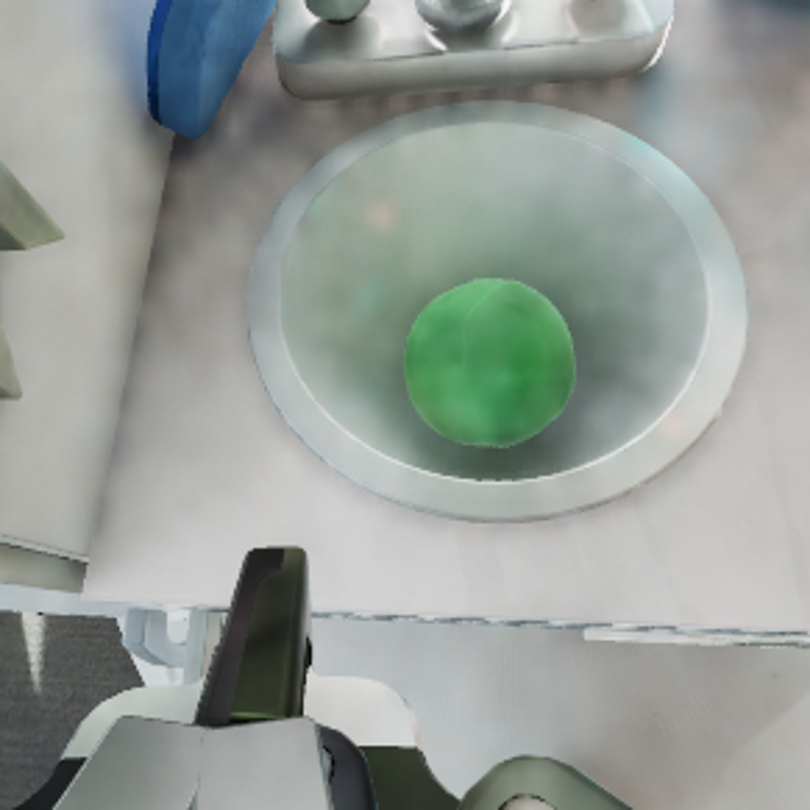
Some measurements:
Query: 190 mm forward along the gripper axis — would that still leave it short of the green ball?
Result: nope
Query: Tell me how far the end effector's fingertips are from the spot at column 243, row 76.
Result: about 240 mm
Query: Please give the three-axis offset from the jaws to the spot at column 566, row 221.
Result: right 104 mm, up 65 mm and forward 171 mm
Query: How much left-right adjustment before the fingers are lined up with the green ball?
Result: right 67 mm
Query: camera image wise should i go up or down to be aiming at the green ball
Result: up
